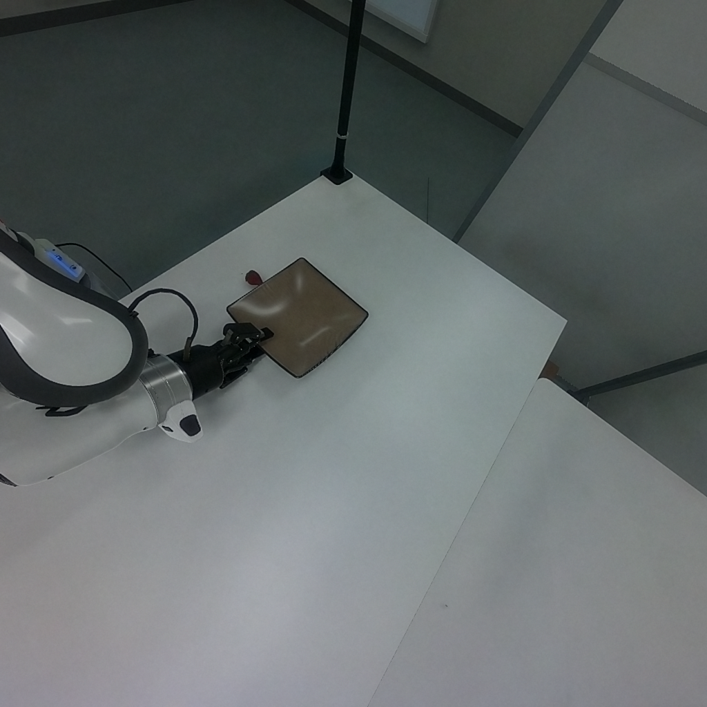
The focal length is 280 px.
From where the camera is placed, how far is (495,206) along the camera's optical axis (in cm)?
109.3

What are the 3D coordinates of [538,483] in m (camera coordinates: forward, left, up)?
(0.566, -0.371, -0.261)

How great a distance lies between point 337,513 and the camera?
0.49 m

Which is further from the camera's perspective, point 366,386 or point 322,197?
point 322,197

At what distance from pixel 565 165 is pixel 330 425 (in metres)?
1.07

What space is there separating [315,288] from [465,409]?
1.369 ft

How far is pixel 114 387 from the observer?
0.828 feet

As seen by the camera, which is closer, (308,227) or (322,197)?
(308,227)

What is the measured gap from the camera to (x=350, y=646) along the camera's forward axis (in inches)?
16.62

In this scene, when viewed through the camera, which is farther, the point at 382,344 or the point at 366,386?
the point at 382,344

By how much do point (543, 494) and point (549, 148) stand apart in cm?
100.2

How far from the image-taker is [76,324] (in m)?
0.22

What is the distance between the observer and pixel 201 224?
165.7 cm

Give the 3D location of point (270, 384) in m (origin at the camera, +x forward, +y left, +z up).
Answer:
(0.564, 0.166, -0.063)

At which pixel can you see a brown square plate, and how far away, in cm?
(292, 296), 61.8 cm

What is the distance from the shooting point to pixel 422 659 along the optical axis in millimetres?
430

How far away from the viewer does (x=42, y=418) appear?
0.891 ft

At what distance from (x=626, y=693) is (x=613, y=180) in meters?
1.18
